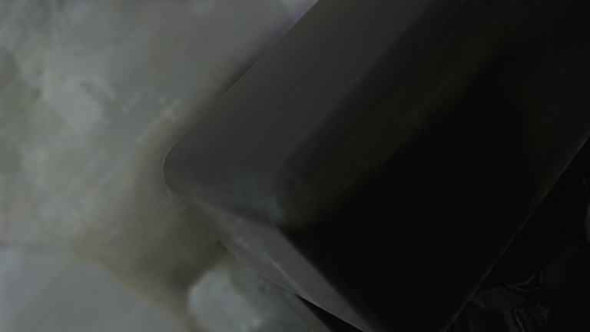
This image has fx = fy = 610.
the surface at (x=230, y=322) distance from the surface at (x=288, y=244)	238 millimetres
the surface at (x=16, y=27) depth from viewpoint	374 millimetres
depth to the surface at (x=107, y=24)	398 millimetres
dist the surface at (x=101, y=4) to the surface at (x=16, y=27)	53 millimetres
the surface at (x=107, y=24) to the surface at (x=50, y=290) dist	176 millimetres
